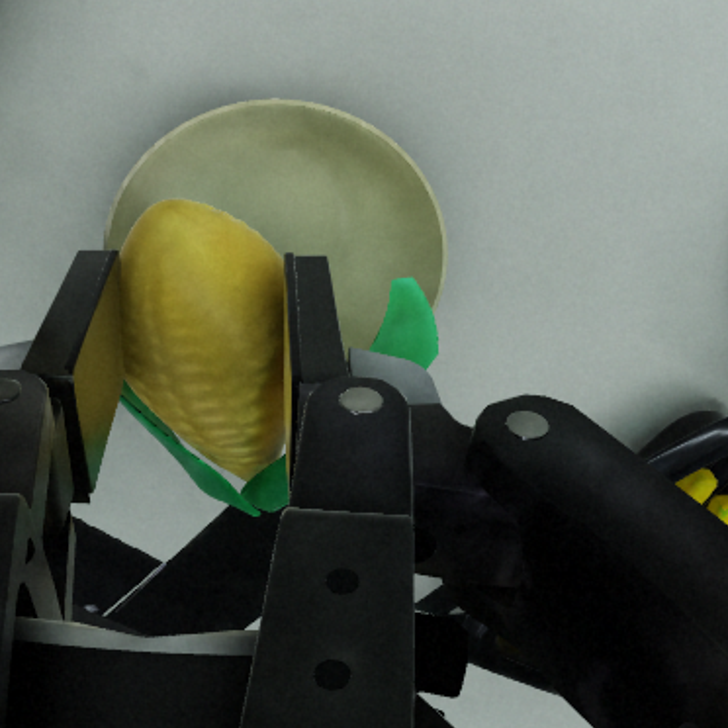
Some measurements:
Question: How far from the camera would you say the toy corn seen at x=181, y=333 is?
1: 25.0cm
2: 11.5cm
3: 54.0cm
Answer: 2

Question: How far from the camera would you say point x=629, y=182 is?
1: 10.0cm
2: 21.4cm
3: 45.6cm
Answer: 2

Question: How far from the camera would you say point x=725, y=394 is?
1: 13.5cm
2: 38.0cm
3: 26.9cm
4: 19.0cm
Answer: 3

